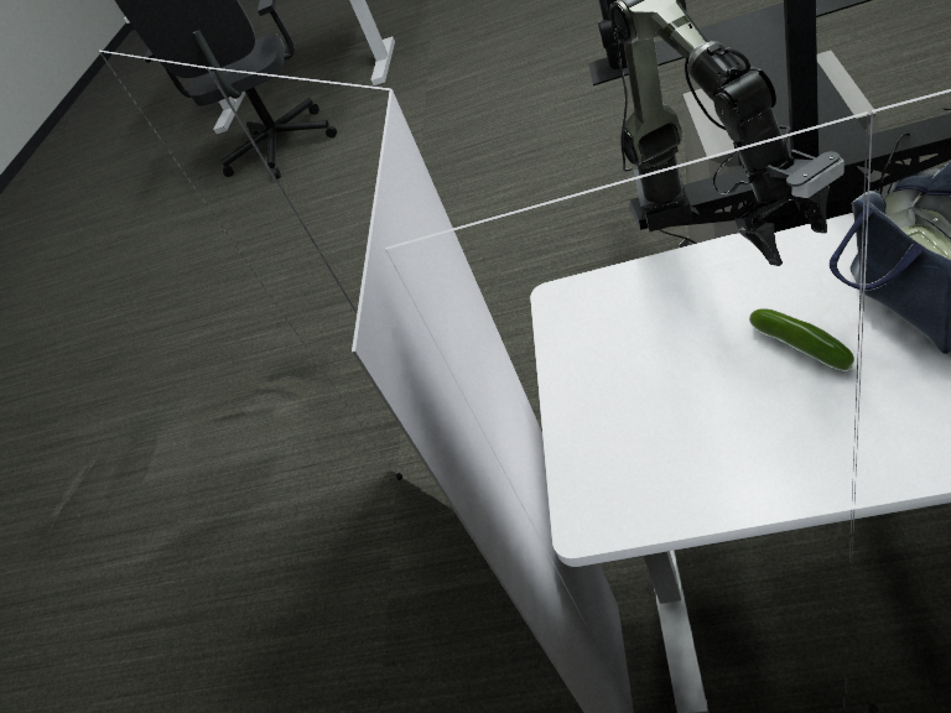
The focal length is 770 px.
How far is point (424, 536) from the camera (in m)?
2.100
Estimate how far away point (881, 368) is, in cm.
112.3
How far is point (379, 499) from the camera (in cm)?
223.9
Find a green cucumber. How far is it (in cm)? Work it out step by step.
Position in the image: (824, 344)
Endpoints: (752, 311), (854, 361)
Apparent size = √((854 - 752)² + (361 - 311)²) = 114 px
Physical size ≈ 17.0 cm
Distance = focal length · physical size / apparent size = 770 · 17.0 / 114 = 114.8 cm
